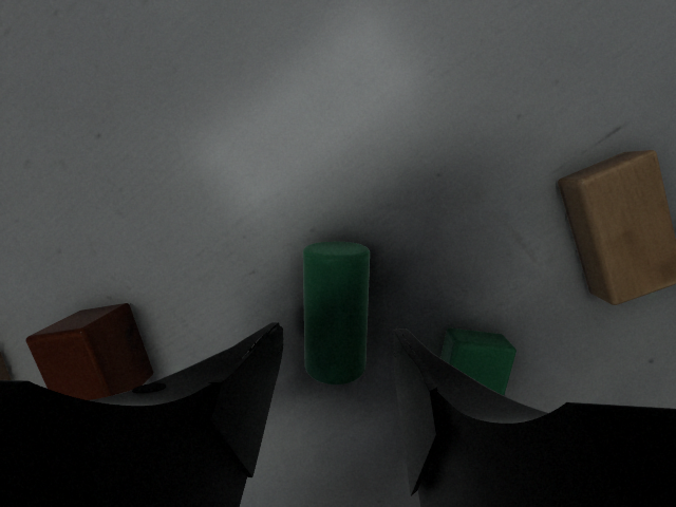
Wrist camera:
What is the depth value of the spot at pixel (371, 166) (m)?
0.152
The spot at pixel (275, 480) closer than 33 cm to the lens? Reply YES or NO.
YES.
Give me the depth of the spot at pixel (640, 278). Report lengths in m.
0.141
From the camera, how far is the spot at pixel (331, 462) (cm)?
19.6
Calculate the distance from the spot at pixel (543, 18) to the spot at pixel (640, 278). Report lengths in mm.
119
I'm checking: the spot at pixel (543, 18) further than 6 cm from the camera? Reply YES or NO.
YES.
